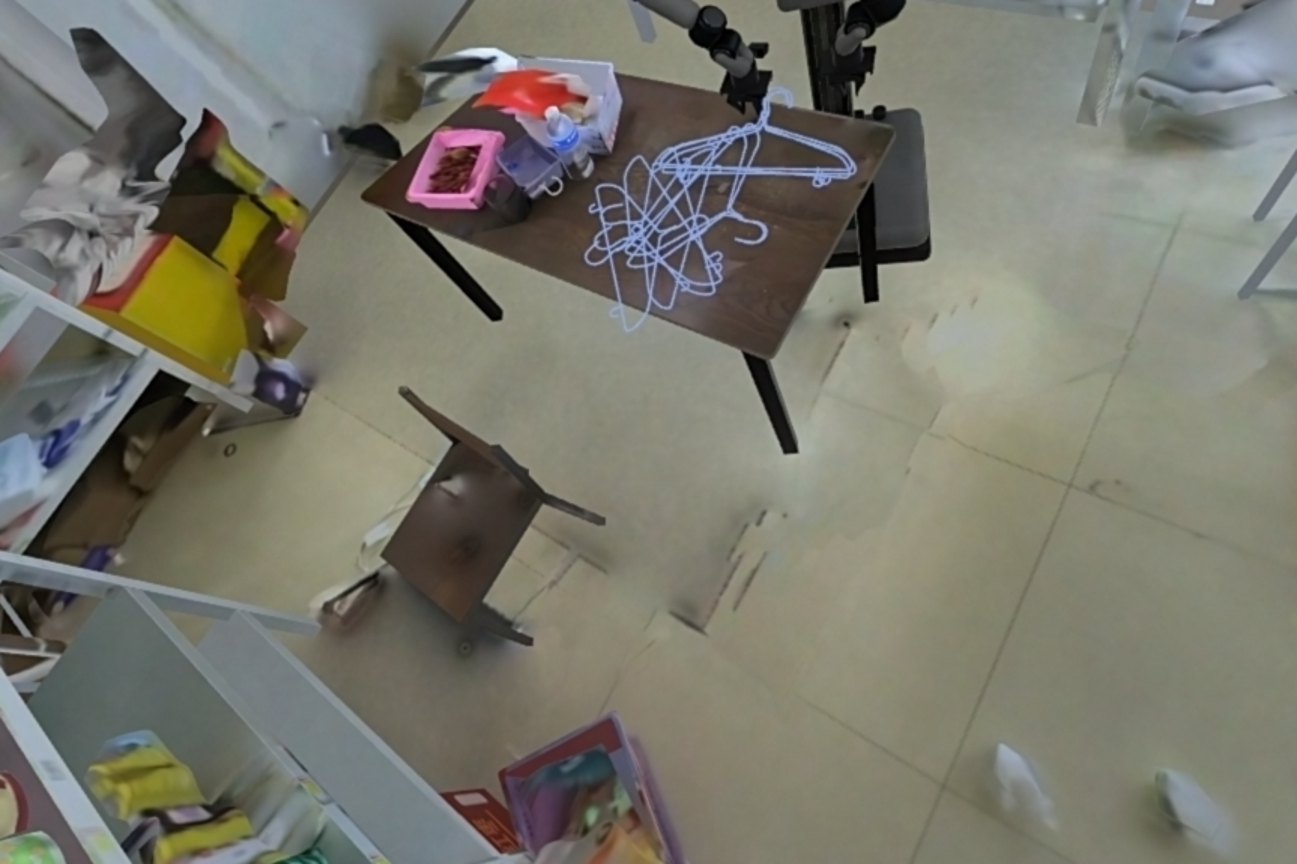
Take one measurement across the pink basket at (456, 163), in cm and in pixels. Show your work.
Real size ≈ 22.9 cm
Edges: (440, 207), (477, 129)
Size in pixels = √((477 − 440)² + (207 − 129)²) = 86 px
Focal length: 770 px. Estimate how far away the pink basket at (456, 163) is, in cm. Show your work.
Depth = focal length × real size / size in pixels = 770 × 22.9 / 86 = 205.0 cm
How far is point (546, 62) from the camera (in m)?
2.027
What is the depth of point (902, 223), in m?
2.192
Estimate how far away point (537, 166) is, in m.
2.027
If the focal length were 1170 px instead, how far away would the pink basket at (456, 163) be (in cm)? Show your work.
Depth = focal length × real size / size in pixels = 1170 × 22.9 / 86 = 311.5 cm
